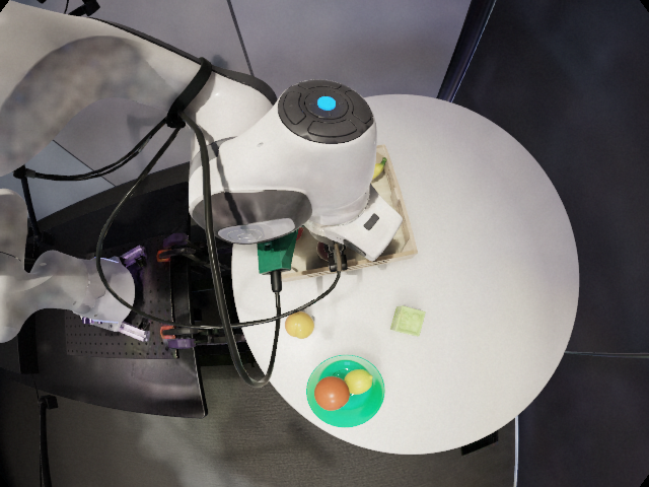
the camera and the yellow orange toy fruit at 303,330 more than 100 centimeters apart? no
the camera and point 219,88 more than 30 centimeters apart? no
the camera and the yellow-green toy block at 408,319 more than 20 centimeters apart? yes
the camera and point 202,456 more than 200 centimeters apart? no
the camera and the toy lemon at 359,386 more than 24 centimeters apart? yes
the camera and point 436,159 more than 90 centimeters apart? no
